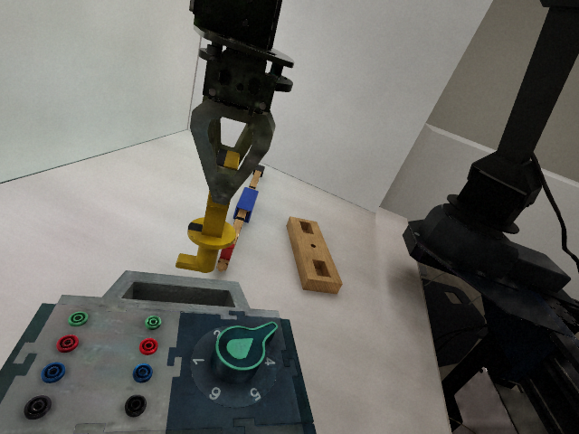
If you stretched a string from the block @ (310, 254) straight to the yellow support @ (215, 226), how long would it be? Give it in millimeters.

308 mm.

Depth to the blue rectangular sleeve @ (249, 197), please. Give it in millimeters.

645 mm.

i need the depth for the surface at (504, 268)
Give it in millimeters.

519 mm.

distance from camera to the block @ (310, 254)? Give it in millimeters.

555 mm.

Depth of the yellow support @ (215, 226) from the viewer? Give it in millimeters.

270 mm.

